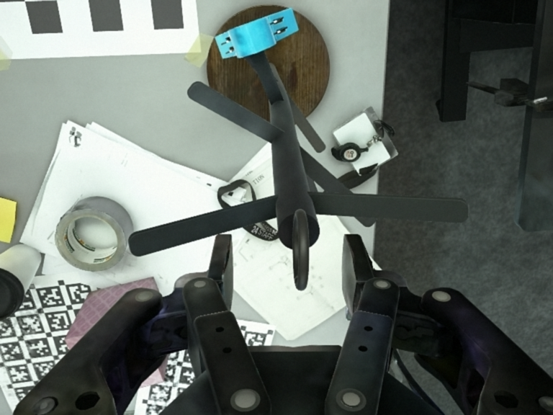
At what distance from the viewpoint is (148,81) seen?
2.272 ft

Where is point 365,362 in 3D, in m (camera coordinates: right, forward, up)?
(0.023, 0.128, -0.040)

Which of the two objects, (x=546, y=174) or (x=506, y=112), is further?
(x=506, y=112)

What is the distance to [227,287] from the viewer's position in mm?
188

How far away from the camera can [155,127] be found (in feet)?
2.35

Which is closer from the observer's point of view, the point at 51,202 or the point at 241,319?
the point at 51,202

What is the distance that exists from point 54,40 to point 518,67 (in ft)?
4.26

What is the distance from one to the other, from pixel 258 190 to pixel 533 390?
25.52 inches

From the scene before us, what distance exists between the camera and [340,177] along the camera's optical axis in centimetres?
76.2

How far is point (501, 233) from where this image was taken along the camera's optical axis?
1.67m

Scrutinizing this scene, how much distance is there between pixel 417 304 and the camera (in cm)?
16.7

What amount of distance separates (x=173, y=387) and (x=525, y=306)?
1406 millimetres

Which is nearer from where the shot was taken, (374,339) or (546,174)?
(374,339)

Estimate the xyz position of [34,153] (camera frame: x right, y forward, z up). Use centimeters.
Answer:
(-35.3, 72.3, 7.9)

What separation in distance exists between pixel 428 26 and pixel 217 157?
94.3cm

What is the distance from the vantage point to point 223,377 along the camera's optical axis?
0.12 metres

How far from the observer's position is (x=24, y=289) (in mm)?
692
